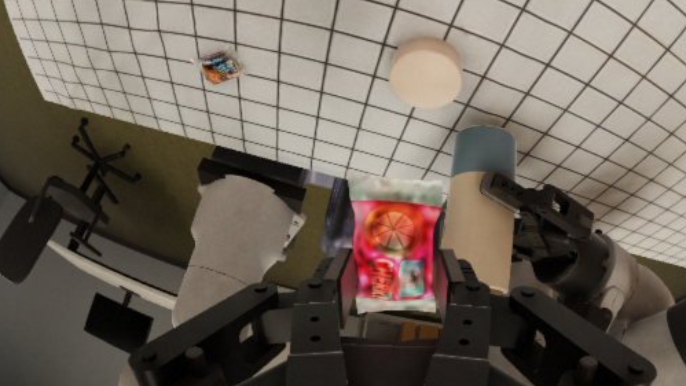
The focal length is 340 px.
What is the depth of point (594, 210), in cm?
44.2
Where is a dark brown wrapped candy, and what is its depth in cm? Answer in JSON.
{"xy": [223, 61], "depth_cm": 30.5}
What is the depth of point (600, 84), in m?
0.27
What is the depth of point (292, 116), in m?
0.37
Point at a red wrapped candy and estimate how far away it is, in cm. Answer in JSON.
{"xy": [392, 230], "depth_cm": 14.9}
